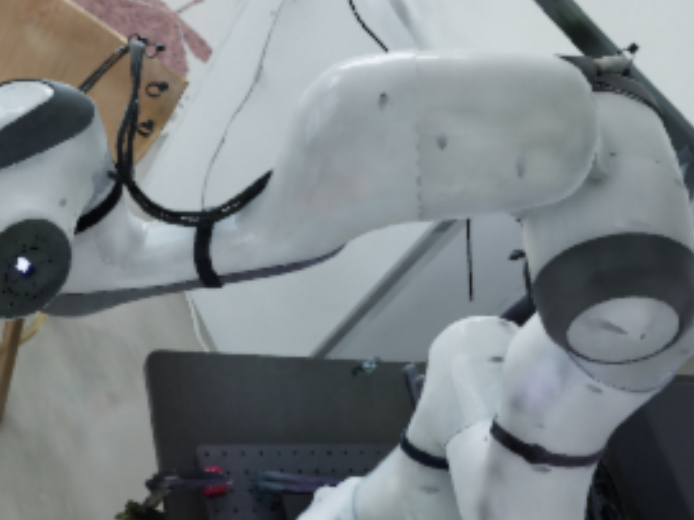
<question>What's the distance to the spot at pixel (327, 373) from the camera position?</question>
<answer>Around 1427 mm.</answer>
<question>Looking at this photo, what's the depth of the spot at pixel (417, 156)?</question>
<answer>Around 626 mm.</answer>
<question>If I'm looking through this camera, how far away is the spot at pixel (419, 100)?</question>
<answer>Around 626 mm.</answer>
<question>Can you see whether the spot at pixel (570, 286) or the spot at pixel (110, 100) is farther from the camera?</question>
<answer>The spot at pixel (110, 100).</answer>
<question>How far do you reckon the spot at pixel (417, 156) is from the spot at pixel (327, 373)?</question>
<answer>Around 834 mm.</answer>
